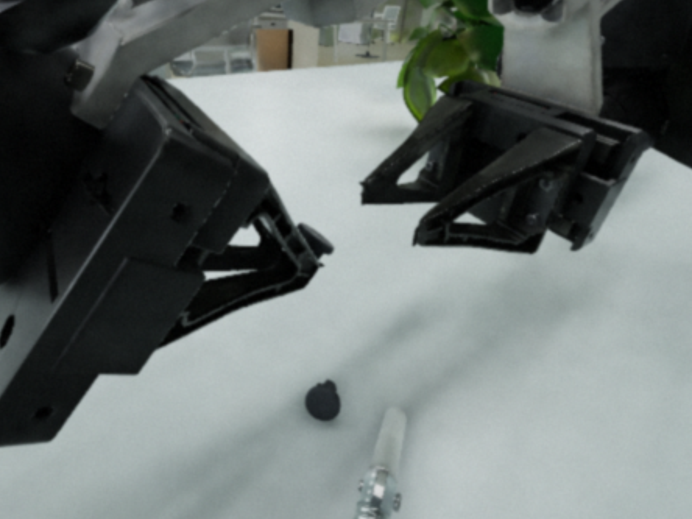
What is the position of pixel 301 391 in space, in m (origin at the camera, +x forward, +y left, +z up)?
(0.222, 0.029, -0.071)

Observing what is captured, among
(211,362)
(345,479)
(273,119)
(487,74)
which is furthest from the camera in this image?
(273,119)

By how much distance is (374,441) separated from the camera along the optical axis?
0.680 ft

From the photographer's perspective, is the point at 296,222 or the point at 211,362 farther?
the point at 296,222

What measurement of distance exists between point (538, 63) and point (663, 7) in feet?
0.254

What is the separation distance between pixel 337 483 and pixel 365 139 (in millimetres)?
508

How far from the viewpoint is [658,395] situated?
259mm

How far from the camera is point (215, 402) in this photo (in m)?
0.209

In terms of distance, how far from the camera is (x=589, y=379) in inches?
10.26

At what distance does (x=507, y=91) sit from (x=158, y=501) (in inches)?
10.48

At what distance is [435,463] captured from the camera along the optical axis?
20.4 cm

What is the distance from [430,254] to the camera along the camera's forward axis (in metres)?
0.349

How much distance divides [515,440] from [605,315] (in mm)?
149

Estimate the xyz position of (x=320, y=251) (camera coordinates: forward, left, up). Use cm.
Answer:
(15.6, 1.3, 0.6)

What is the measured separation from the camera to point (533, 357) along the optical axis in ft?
0.880

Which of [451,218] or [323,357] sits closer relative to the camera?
[451,218]

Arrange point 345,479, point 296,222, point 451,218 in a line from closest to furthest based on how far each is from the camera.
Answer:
point 451,218
point 345,479
point 296,222

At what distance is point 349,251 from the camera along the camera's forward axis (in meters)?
0.337

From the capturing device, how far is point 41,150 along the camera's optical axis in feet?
0.187

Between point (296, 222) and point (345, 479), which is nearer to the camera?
point (345, 479)

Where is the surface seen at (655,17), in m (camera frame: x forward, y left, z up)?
(0.196, -0.157, 0.129)

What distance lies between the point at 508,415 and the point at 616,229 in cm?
30.0
